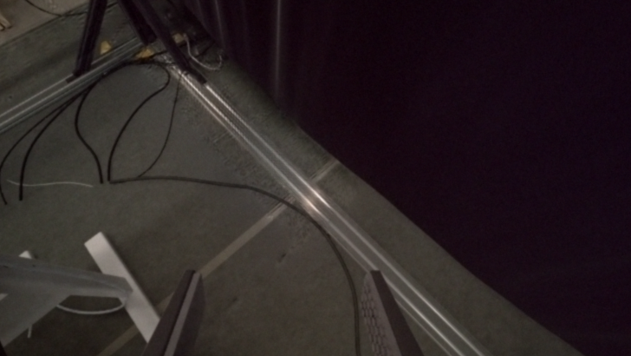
The camera's distance to the surface at x=80, y=93 is greater than its distance to the surface at x=406, y=11 by 20.5 inches.
The image puts the surface at x=239, y=54 at a depth of 45.6 inches.
From the camera's viewpoint, the closer of the surface at x=295, y=242 and the surface at x=521, y=179 is the surface at x=521, y=179.
From the camera's viewpoint, the closer of the surface at x=625, y=27 and the surface at x=259, y=53 is the surface at x=625, y=27.
The vector from the surface at x=625, y=27 to the surface at x=521, y=179 has a length of 11.9 inches.
The vector from the surface at x=295, y=242 to the surface at x=239, y=54 has a length of 30.1 inches.
